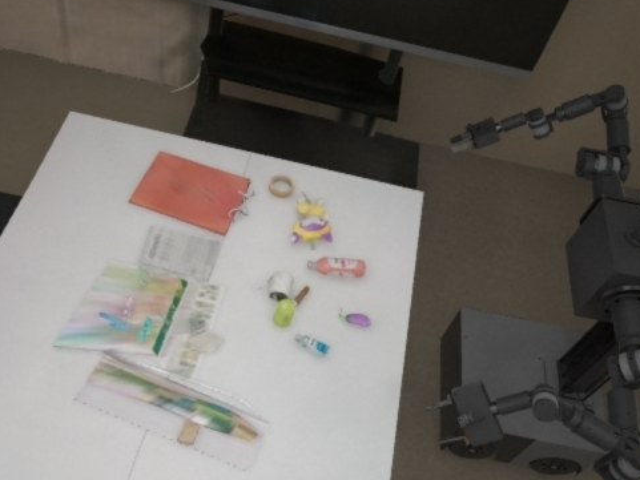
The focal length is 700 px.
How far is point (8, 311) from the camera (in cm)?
229.4
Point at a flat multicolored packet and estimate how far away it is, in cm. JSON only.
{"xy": [145, 310], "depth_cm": 233.8}
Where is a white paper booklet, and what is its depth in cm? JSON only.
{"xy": [189, 251], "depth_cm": 249.9}
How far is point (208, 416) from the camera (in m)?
2.14
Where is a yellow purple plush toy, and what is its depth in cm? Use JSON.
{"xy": [312, 232], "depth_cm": 253.0}
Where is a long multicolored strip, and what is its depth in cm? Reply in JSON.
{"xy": [123, 383], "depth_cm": 217.8}
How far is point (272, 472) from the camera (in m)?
2.08
